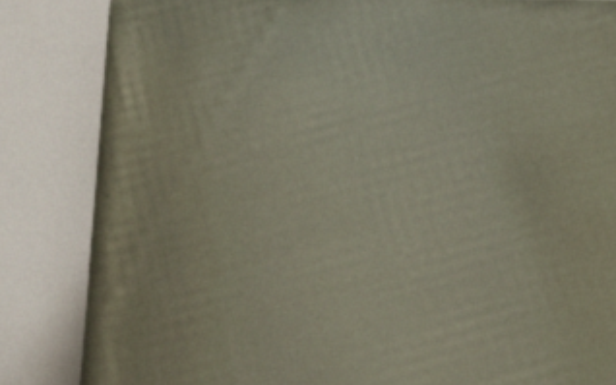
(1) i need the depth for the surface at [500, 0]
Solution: Approximately 3.8 in.
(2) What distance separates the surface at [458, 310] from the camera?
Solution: Approximately 3.4 in.
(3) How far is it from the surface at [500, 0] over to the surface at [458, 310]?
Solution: Approximately 1.2 in.
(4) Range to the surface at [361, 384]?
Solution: Approximately 3.3 in.
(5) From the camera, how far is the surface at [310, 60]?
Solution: Approximately 3.8 in.
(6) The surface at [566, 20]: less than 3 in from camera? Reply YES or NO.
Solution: NO.
